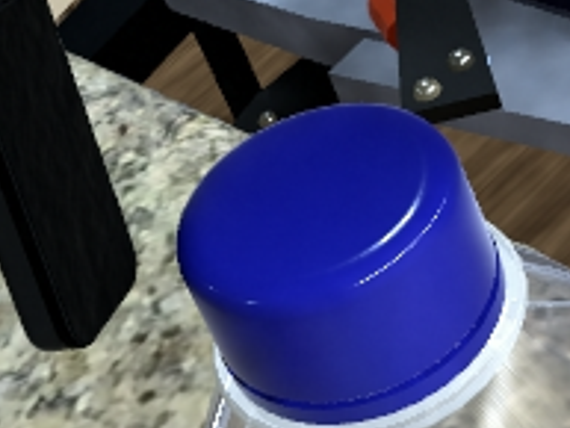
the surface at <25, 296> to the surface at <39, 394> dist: 264 millimetres
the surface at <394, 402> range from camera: 148 millimetres
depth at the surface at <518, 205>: 1619 millimetres
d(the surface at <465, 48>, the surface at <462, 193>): 284 millimetres
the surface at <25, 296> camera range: 156 millimetres
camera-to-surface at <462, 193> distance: 147 millimetres
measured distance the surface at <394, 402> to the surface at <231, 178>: 30 millimetres
